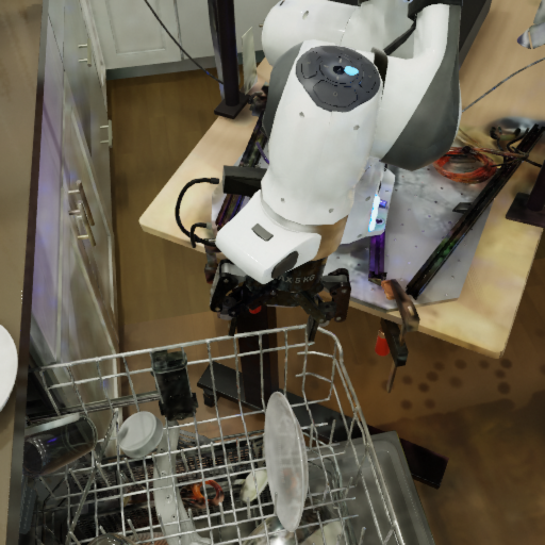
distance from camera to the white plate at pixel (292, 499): 0.97 metres.
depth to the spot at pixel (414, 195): 1.25 metres.
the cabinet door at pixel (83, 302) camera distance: 1.39 metres.
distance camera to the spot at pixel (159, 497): 1.06 metres.
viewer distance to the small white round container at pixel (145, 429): 1.06 metres.
